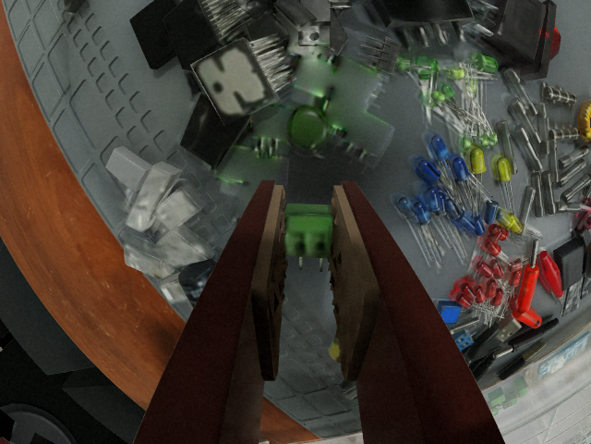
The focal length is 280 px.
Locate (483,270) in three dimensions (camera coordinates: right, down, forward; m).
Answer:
(0.080, 0.021, 0.102)

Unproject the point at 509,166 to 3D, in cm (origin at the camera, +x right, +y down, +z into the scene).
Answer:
(8.2, -2.1, 8.5)

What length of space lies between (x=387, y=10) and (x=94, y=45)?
119 millimetres

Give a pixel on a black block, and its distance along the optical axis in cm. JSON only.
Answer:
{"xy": [197, 141], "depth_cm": 9.4}

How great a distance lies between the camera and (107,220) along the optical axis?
12.0 cm

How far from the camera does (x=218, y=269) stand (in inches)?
1.44

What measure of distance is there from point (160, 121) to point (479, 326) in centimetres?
17.8

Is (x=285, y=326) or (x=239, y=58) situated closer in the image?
(x=239, y=58)

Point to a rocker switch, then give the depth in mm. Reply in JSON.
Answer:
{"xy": [522, 38], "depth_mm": 59}

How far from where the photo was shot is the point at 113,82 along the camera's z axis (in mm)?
92

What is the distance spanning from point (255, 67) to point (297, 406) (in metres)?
0.190

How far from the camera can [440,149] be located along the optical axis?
86 millimetres

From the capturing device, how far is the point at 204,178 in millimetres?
105

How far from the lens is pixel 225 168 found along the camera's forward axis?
0.337 ft

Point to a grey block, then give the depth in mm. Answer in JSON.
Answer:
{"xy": [133, 175], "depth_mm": 99}

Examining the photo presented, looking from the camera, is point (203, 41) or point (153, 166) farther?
point (153, 166)

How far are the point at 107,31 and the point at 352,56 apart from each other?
0.338ft

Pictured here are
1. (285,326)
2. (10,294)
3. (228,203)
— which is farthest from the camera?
(10,294)

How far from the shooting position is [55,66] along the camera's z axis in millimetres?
91

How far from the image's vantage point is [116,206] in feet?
0.382
